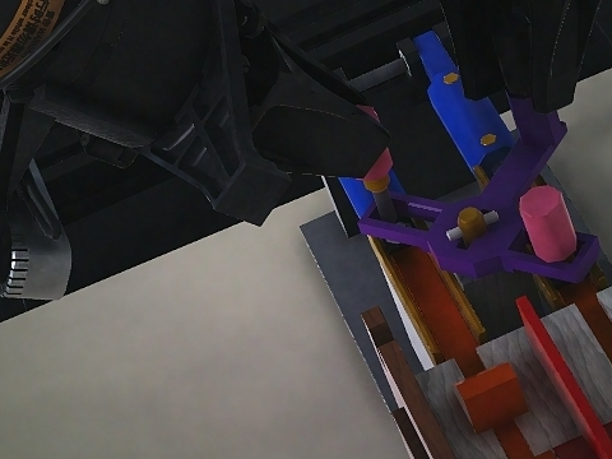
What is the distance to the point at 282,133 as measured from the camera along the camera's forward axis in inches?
34.34

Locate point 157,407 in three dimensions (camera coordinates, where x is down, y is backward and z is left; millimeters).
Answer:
(75, -1029, 63)

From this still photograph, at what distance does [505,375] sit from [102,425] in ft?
0.821

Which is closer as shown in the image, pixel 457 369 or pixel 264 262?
pixel 457 369

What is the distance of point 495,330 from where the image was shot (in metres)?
0.918

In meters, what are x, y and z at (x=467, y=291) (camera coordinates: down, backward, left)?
(0.023, -0.901, -0.060)

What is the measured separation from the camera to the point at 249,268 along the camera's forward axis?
42.26 inches

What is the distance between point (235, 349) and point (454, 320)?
6.56 inches

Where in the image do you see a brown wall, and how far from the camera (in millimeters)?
[418,420], 816 millimeters

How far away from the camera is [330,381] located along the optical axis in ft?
3.311

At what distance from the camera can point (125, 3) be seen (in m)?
0.815

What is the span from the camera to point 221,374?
1.031 metres

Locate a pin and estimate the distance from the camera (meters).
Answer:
(542, 231), 0.870 meters

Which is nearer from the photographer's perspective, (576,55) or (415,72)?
(576,55)

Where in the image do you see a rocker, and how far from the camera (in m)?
[482, 253], 0.896 m

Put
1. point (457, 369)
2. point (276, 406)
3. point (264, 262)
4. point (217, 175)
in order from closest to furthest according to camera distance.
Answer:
point (217, 175), point (457, 369), point (276, 406), point (264, 262)

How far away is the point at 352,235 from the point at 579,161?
0.104 metres

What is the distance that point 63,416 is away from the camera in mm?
1042

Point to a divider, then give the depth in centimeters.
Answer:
(587, 445), 82.4 centimeters

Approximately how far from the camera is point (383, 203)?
923 mm

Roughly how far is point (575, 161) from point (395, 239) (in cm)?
16.6
